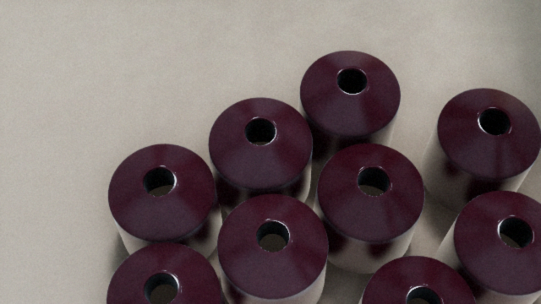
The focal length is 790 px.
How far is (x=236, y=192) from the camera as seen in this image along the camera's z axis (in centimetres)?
22.1

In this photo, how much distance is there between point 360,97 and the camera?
0.728 feet

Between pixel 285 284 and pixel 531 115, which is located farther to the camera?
pixel 531 115

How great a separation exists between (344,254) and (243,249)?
0.033m

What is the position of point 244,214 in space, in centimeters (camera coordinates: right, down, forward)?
(-0.7, 1.6, 20.9)

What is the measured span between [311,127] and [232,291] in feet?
0.173

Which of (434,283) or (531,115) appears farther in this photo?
(531,115)

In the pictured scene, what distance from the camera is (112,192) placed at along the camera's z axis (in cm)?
21.5

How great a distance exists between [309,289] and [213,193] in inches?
1.45

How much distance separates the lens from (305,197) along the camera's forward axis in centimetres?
23.9

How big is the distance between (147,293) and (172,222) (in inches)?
0.78

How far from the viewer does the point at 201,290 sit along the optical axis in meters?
0.200

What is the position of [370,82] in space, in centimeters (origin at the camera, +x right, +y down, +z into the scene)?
(2.8, -2.0, 22.4)

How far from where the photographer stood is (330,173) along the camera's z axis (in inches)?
8.47

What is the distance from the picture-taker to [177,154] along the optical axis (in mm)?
218

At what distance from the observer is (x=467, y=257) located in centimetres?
20.5
